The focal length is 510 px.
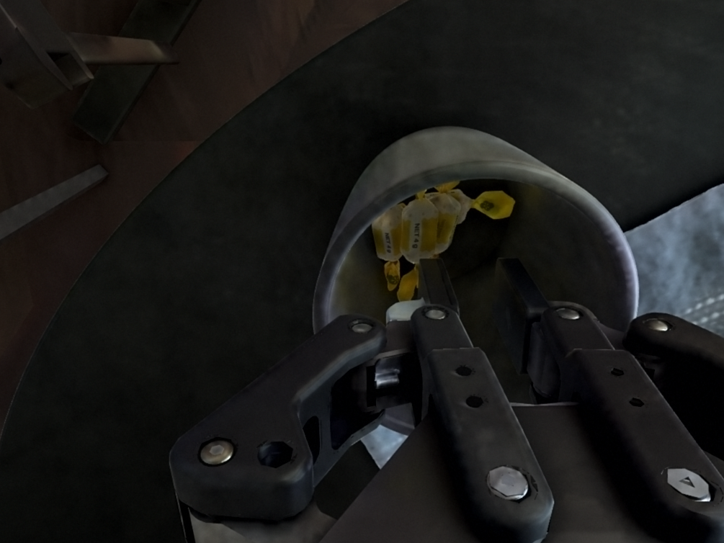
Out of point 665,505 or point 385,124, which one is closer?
point 665,505

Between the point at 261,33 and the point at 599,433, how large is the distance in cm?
93.4

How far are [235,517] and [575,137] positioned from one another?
209 millimetres

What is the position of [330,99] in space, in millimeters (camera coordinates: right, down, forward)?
(-14, -74, 220)

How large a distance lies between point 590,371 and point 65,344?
26.5cm

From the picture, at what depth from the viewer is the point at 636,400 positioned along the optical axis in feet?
0.30

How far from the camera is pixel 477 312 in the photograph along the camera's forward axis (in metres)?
0.22

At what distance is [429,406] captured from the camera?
4.09 inches

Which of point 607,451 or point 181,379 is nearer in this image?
point 607,451

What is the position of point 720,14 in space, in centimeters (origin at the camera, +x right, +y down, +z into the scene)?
(14.4, -10.3, 20.7)

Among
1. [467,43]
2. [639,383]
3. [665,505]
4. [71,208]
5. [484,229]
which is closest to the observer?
[665,505]

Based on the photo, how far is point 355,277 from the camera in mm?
203

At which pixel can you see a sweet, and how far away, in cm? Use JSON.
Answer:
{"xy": [485, 203], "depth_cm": 21.8}

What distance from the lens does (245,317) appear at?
0.26m

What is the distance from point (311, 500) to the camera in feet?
0.28

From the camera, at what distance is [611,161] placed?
0.23m

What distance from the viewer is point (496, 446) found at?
0.08 m

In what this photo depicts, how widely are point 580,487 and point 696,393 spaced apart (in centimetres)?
5.9
